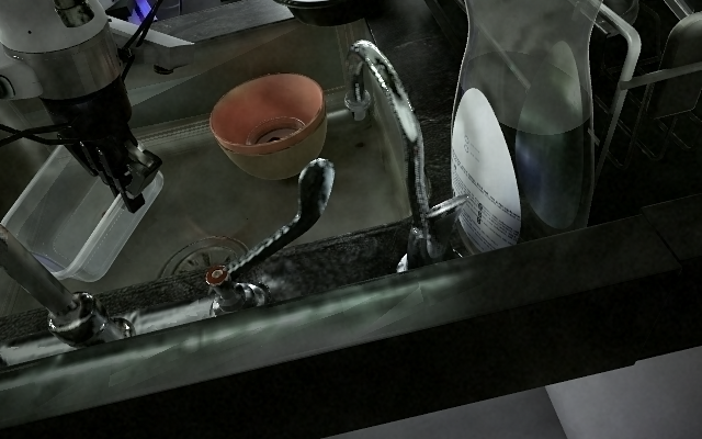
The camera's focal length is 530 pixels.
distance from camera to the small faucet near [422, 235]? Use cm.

35

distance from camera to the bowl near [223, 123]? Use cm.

70

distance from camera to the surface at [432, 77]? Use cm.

56

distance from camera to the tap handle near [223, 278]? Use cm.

34

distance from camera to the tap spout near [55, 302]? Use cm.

33

